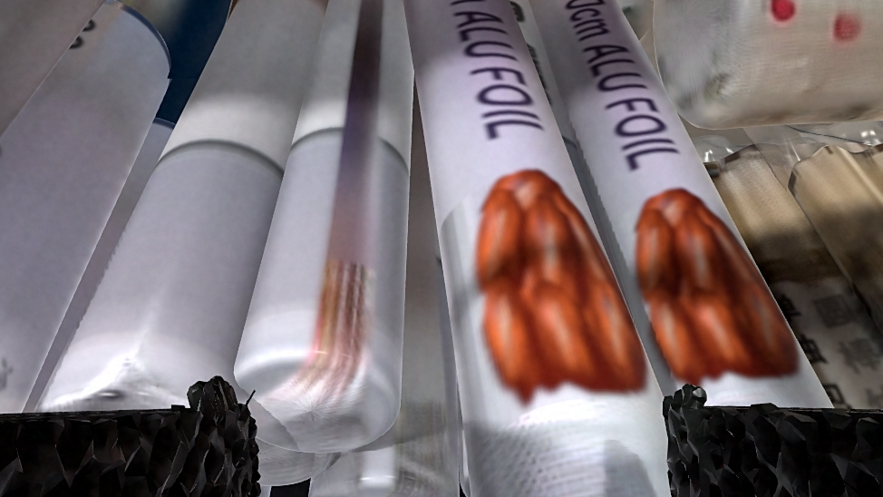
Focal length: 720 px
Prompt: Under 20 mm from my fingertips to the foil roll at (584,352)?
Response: no

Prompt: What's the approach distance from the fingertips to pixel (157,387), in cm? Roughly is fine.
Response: 5 cm

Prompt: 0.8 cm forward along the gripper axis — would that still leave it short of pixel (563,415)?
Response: yes

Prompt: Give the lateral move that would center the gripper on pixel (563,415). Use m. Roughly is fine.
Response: right 0.02 m

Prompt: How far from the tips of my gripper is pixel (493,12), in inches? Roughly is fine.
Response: 6 in

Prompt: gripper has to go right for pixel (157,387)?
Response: no

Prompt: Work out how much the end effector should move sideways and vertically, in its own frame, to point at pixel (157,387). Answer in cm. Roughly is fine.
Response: left 6 cm; down 1 cm

